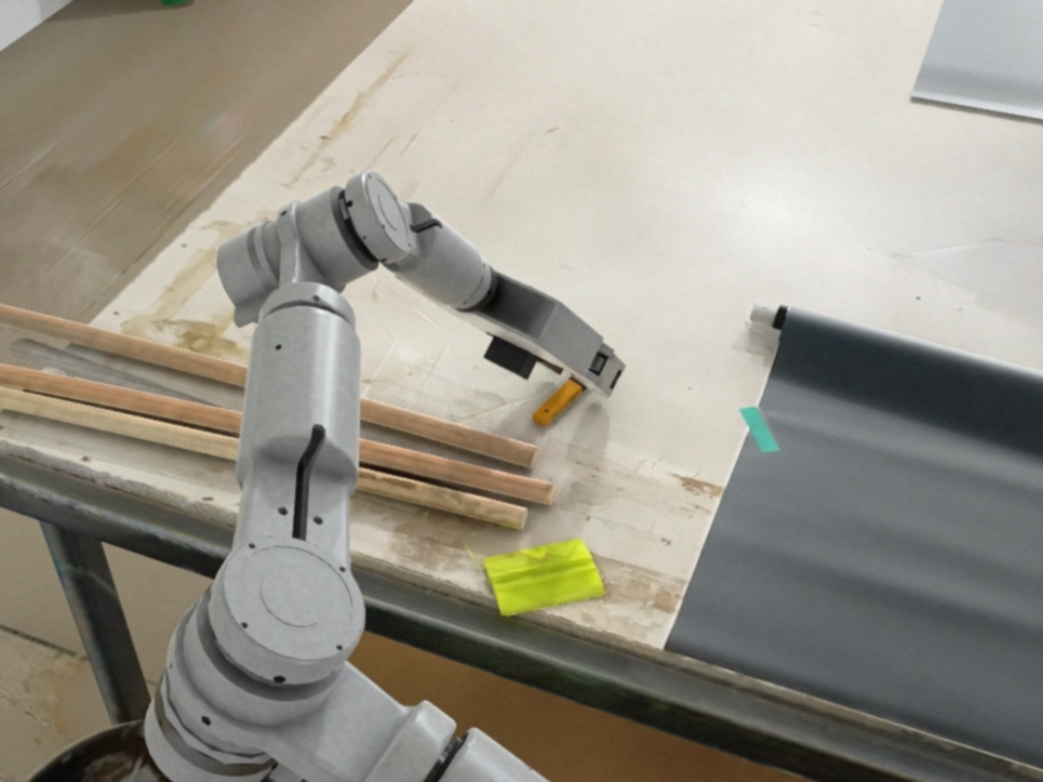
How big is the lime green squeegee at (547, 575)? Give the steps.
Physical size: about 9.3 cm
Edges: (492, 587), (595, 566)
Size in the image = sqrt((595 - 492)^2 + (587 - 566)^2) = 105 px
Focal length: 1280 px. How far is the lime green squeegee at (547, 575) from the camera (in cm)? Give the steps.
Distance = focal length * physical size / size in the image = 1280 * 9.3 / 105 = 113.4 cm
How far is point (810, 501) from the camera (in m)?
1.187
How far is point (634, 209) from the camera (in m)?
1.544
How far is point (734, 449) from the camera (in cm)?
123.9
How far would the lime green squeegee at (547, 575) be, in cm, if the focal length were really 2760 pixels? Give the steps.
Distance = focal length * physical size / size in the image = 2760 * 9.3 / 105 = 244.5 cm
